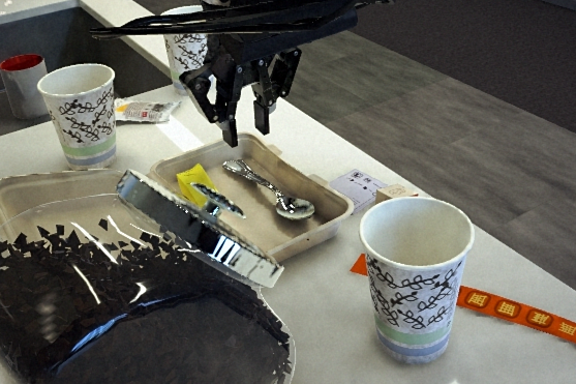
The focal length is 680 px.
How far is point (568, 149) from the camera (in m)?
2.460
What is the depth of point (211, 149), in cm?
82.9
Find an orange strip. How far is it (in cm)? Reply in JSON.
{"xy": [514, 314], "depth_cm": 59.2}
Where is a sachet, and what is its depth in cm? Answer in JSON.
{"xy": [125, 113], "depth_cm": 94.9}
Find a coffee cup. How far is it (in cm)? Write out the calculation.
Position in the image: (413, 312)
Endpoints: (410, 196), (439, 357)
Size in the image = sqrt((439 - 410)**2 + (357 - 196)**2) = 164 px
Real size ~ 13.2 cm
Distance from the camera = focal length * real size / size in the image = 680 * 13.2 / 164 = 54.7 cm
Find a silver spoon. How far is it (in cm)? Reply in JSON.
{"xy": [298, 206], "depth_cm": 73.8}
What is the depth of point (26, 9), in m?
1.419
